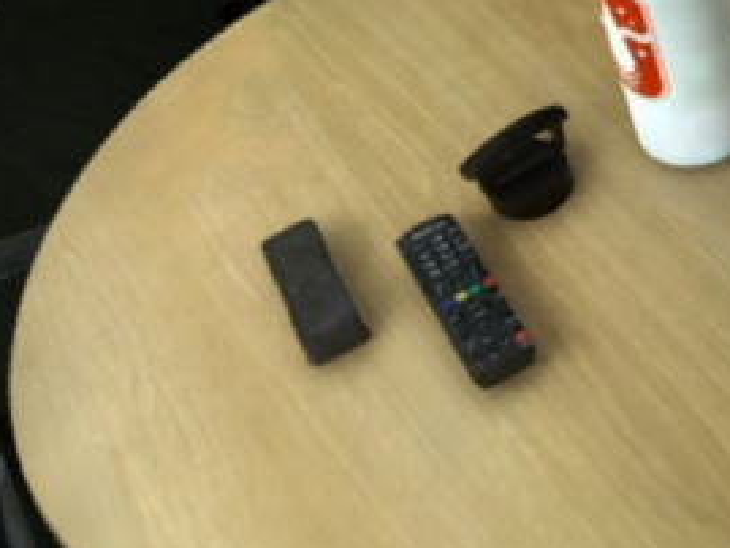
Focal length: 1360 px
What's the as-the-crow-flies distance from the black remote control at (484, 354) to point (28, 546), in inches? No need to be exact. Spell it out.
twenty-five inches
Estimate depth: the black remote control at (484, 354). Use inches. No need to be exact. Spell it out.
thirty-seven inches
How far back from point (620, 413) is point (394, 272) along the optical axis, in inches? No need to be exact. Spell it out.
six inches
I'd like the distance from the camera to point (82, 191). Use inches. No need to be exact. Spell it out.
forty-nine inches
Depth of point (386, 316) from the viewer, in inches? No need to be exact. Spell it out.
forty inches
